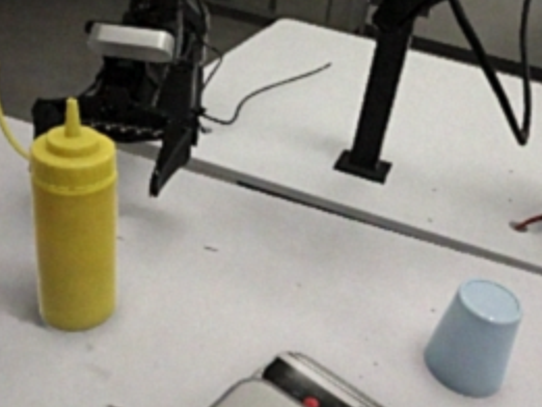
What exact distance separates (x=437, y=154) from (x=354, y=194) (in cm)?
20.8

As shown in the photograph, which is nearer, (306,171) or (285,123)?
(306,171)

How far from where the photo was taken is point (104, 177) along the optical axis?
46.0cm

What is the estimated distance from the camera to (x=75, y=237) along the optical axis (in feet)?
1.547

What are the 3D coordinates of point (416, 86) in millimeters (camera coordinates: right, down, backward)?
(287, -232, -1154)

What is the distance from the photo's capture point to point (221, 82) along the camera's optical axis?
1.034 meters

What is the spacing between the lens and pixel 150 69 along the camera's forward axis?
61.7cm

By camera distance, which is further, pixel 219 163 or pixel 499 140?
pixel 499 140

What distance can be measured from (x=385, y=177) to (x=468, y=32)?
0.551 metres

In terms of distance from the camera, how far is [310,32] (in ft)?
4.429

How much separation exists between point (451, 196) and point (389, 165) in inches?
3.87

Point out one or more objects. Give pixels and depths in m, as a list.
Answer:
- light blue cup [476, 366]: 0.503 m
- yellow squeeze bottle [73, 214]: 0.460 m

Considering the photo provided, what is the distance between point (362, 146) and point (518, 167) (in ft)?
0.924

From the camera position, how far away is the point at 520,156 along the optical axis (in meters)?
0.949

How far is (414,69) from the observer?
123.6 cm

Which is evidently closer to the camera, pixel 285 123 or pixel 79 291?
pixel 79 291

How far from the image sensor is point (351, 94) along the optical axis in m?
1.071

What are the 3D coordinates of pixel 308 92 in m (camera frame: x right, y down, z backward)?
(0.067, -0.198, -1.050)
